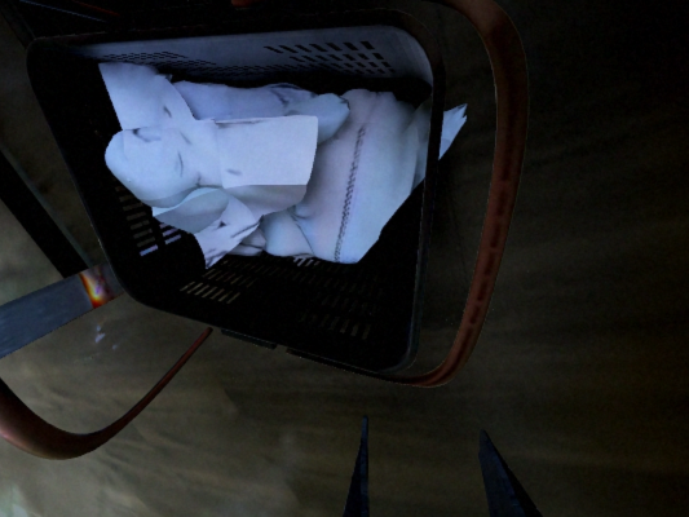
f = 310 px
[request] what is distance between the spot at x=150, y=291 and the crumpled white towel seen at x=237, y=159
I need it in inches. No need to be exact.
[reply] Looks like 8 inches.
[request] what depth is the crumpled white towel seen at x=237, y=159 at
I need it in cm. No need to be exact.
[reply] It's 29 centimetres away.
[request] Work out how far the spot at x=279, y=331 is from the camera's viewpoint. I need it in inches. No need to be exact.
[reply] Estimated at 12 inches.
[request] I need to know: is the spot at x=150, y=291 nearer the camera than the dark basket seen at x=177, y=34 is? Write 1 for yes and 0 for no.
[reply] 0
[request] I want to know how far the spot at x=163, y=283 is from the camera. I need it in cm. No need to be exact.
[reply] 40 centimetres or so.
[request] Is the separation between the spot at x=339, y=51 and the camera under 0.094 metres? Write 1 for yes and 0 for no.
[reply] 0
